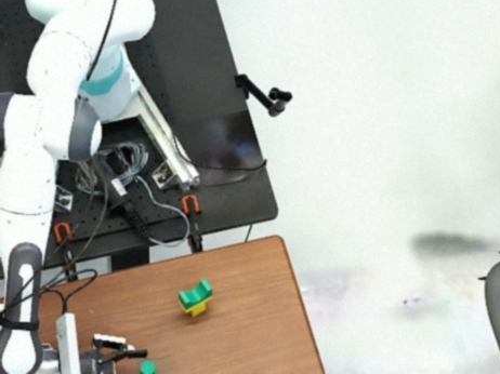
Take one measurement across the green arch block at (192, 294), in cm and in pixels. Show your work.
True size ≈ 6.5 cm
Opposite edges: (180, 302), (209, 286)
Size in the image = √((209 − 180)² + (302 − 286)²) = 33 px
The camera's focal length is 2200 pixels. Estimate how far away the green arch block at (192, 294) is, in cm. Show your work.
Distance = focal length × true size ÷ size in the image = 2200 × 6.5 ÷ 33 = 433.3 cm
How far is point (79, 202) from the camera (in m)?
4.51
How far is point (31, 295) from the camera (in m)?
3.97
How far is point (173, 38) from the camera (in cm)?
475.1
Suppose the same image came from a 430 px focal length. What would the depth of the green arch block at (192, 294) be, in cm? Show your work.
Distance = focal length × true size ÷ size in the image = 430 × 6.5 ÷ 33 = 84.7 cm
